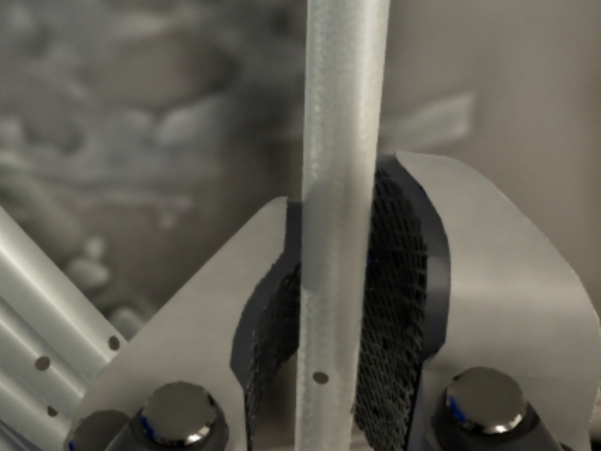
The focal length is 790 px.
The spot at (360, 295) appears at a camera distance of five inches.
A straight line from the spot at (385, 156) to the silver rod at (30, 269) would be three inches long.
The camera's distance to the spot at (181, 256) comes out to six inches.
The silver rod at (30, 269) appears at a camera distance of six inches.
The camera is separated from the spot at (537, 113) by five inches.
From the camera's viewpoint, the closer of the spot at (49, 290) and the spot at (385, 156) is the spot at (385, 156).
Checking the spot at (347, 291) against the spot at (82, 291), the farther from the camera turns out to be the spot at (82, 291).
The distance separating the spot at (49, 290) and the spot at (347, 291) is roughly two inches.
